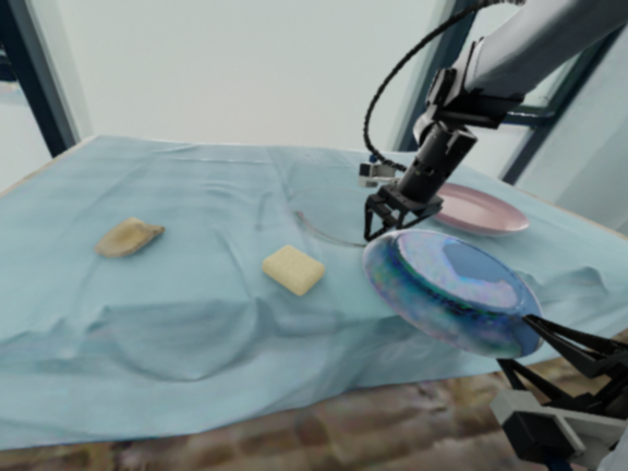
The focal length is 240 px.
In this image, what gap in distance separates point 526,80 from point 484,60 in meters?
0.042

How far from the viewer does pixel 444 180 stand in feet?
1.294

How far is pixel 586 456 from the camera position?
0.774 ft

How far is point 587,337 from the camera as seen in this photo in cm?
30.1

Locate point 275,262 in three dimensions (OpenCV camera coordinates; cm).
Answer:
(-6.3, 3.9, 34.4)

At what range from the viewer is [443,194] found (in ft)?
2.455

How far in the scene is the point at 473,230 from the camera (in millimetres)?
562

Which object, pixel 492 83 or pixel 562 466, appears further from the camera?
pixel 492 83

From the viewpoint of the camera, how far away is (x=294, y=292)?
328 mm

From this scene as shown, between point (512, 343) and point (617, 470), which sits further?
point (512, 343)

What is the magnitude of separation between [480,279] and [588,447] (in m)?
0.189

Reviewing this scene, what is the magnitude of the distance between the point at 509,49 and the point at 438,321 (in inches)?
11.20

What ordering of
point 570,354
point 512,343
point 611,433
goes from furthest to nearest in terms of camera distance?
point 512,343, point 570,354, point 611,433

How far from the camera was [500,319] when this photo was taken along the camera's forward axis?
33.3 cm

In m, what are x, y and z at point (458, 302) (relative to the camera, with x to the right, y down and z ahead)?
(0.174, 0.086, 0.342)

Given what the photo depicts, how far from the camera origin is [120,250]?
312 mm

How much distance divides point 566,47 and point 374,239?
29.6cm
